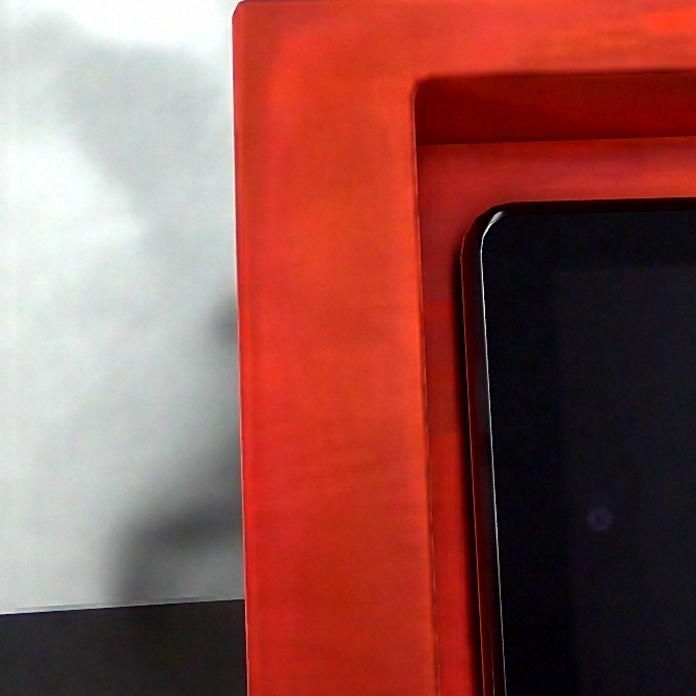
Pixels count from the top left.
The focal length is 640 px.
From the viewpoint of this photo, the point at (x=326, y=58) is 8.5 cm away.
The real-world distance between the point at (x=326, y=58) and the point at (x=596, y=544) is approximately 7.7 cm.
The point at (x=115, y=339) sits 29.3 cm from the camera.
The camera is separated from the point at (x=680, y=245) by 9.5 cm.
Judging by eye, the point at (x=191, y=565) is 28.3 cm from the camera.
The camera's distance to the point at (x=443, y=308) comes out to 10.4 cm.
